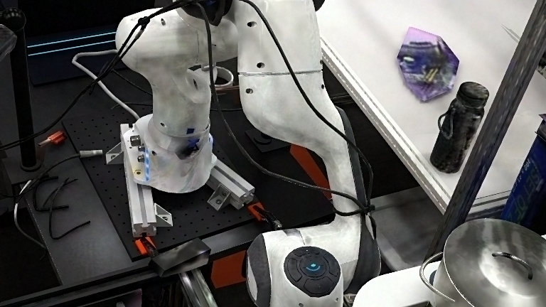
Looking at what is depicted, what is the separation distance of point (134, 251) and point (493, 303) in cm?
91.9

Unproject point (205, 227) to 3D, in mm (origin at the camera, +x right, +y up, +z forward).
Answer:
(-140, -153, 1441)

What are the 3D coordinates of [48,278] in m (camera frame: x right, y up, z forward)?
(-0.724, -0.403, 2.260)

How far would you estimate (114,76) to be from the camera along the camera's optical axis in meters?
1.797

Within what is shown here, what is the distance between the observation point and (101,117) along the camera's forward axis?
1.650m

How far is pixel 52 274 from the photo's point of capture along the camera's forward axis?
7.454ft

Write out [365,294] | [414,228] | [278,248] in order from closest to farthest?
[365,294], [278,248], [414,228]

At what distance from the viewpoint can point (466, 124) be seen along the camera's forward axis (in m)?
1.665

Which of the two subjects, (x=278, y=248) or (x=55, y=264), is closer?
(x=278, y=248)

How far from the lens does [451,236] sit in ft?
2.043

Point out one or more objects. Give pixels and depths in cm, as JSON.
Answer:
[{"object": "purple bag", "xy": [430, 65], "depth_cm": 211.1}, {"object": "black flask", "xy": [466, 121], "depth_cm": 166.0}, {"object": "metal pot", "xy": [448, 293], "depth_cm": 59.8}]

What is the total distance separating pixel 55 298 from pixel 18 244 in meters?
1.836

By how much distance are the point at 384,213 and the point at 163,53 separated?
3.857 ft

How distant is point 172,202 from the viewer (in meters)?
1.481

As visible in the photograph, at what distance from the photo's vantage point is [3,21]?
1248 millimetres

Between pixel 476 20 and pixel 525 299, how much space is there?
196.2 centimetres

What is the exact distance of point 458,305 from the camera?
0.587 metres

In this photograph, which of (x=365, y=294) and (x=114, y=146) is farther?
(x=114, y=146)
